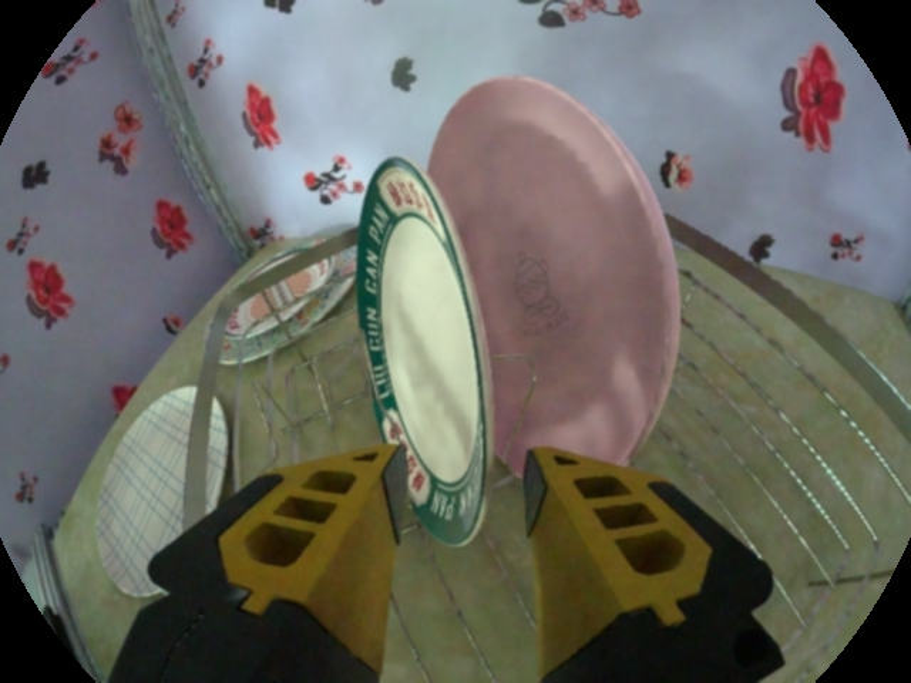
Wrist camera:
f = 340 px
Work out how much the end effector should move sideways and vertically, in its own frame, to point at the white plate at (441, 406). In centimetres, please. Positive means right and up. -1.2, -1.9
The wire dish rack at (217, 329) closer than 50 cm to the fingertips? yes
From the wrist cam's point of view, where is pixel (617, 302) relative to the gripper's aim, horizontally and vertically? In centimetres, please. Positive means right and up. 5.5, 3.3
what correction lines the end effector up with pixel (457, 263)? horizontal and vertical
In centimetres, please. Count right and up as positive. -0.4, 5.3
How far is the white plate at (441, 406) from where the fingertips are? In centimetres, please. 5.6
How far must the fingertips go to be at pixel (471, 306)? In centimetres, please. 4.4
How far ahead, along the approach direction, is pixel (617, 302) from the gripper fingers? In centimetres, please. 4.6
